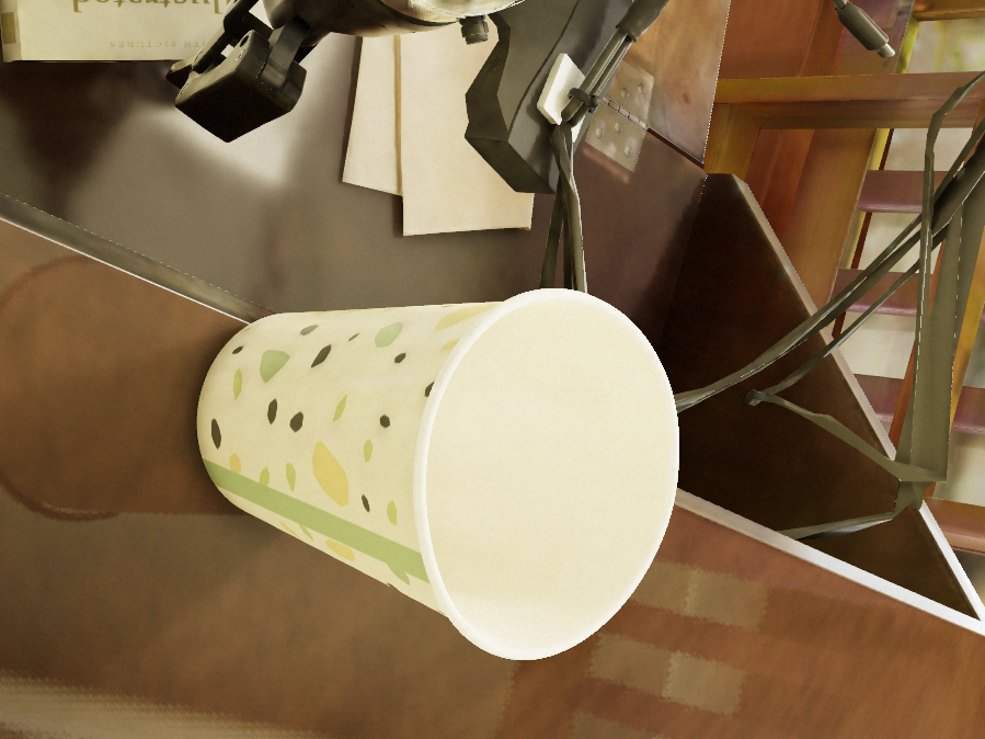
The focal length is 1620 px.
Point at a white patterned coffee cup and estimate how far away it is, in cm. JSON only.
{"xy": [445, 490], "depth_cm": 46.0}
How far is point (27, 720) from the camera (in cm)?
41.6
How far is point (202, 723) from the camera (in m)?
0.45
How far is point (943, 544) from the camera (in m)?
0.81
